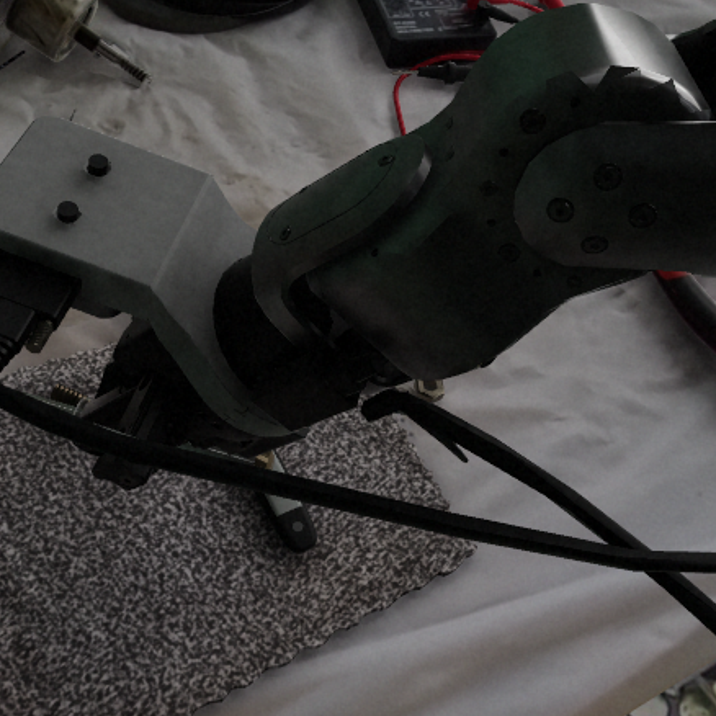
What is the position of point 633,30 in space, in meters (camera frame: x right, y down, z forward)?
(0.061, -0.073, 0.205)

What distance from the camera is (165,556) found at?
38.5 centimetres

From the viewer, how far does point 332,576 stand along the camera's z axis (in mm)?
390

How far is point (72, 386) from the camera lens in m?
0.424

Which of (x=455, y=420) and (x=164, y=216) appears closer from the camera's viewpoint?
(x=455, y=420)

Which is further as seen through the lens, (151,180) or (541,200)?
(151,180)

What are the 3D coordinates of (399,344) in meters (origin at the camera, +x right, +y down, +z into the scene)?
(0.010, -0.004, 0.230)

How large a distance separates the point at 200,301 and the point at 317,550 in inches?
6.40

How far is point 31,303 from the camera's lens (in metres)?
0.246

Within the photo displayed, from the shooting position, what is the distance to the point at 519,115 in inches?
7.60

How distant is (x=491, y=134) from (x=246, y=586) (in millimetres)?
244

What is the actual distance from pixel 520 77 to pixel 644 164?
3.2 cm

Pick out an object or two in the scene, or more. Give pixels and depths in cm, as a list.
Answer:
- black multimeter (435, 15): 59.2 cm

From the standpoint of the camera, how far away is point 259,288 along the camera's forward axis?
0.792 feet

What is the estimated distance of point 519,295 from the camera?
0.220 m

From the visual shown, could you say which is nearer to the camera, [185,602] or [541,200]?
[541,200]

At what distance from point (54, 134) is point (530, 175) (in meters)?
0.148

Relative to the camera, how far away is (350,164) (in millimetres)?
234
